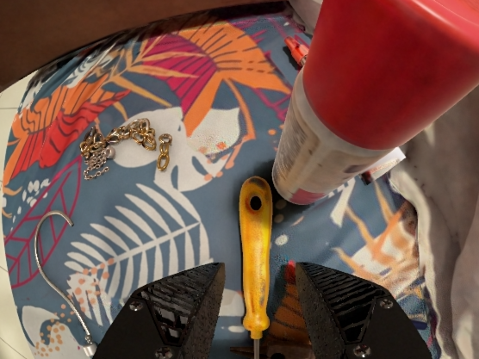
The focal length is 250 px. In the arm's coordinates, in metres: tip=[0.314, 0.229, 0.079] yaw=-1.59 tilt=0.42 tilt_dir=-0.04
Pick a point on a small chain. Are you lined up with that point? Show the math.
Small chain: pixel (102, 159)
Where the gripper would land: (259, 267)
Error right in the image ≈ -0.113 m
Error up in the image ≈ 0.066 m
Image right, in the arm's axes = (cos(yaw), sin(yaw)) = (cos(-1.59), sin(-1.59)) = (-0.019, -1.000)
Image up, in the arm's axes = (-sin(yaw), cos(yaw)) = (1.000, -0.019)
Move = error right · image right + error up · image up = -0.113 · (-0.019, -1.000) + 0.066 · (1.000, -0.019) = (0.068, 0.112) m
Goal = tip + move = (0.314, 0.229) + (0.068, 0.112) = (0.382, 0.341) m
Distance to move = √(0.068² + 0.112²) = 0.131 m
Lined up (within 0.02 m)? 0.131 ≥ 0.02, so no
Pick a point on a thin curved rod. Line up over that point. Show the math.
Thin curved rod: pixel (63, 213)
Where the gripper would land: (259, 267)
Error right in the image ≈ -0.143 m
Error up in the image ≈ 0.024 m
Image right, in the arm's axes = (cos(yaw), sin(yaw)) = (cos(-1.59), sin(-1.59)) = (-0.019, -1.000)
Image up, in the arm's axes = (-sin(yaw), cos(yaw)) = (1.000, -0.019)
Move = error right · image right + error up · image up = -0.143 · (-0.019, -1.000) + 0.024 · (1.000, -0.019) = (0.027, 0.143) m
Goal = tip + move = (0.314, 0.229) + (0.027, 0.143) = (0.341, 0.372) m
Distance to move = √(0.027² + 0.143²) = 0.146 m
Lined up to begin with (within 0.02 m)? 0.146 ≥ 0.02, so no
